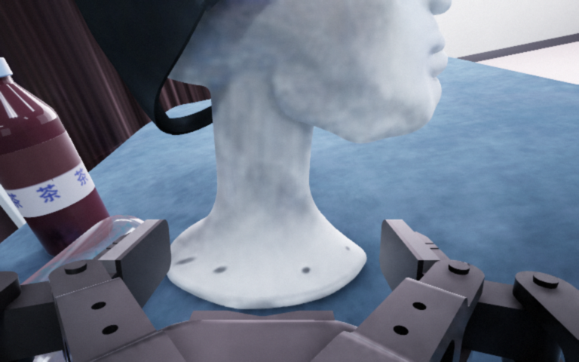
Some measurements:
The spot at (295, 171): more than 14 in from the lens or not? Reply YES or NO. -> NO
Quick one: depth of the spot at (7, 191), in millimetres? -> About 258 mm
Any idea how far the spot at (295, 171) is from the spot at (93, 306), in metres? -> About 0.143 m
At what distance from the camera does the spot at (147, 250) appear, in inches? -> About 4.4 in
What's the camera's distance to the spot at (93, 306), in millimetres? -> About 64 mm
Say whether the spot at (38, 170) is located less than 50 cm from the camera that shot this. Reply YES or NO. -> YES
